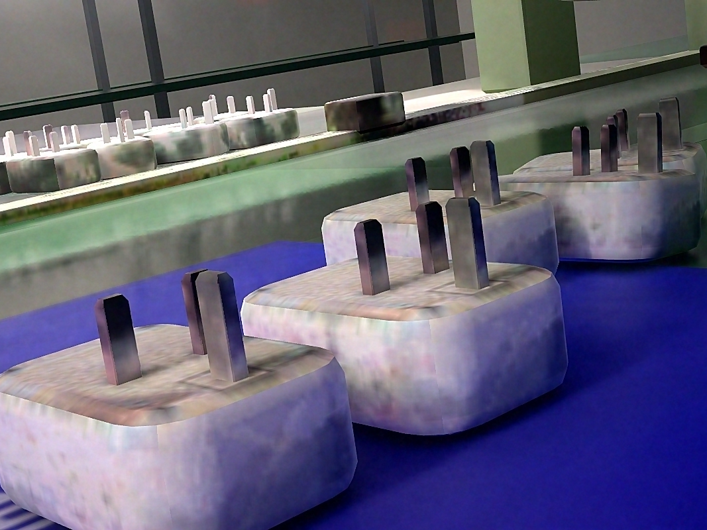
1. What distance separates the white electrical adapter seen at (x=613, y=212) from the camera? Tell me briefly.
Somewhere near 41.8 cm.
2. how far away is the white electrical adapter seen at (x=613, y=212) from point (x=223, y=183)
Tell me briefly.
I get 59.6 cm.
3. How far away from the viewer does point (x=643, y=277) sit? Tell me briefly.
Maybe 40.7 cm.
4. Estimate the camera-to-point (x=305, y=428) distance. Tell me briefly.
It's about 23.8 cm away.
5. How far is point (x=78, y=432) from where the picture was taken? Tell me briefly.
It's about 23.3 cm away.
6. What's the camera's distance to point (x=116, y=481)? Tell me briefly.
Approximately 22.5 cm.
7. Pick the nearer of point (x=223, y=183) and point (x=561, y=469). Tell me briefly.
Going with point (x=561, y=469).
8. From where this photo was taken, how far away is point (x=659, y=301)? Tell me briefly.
It's about 37.3 cm away.
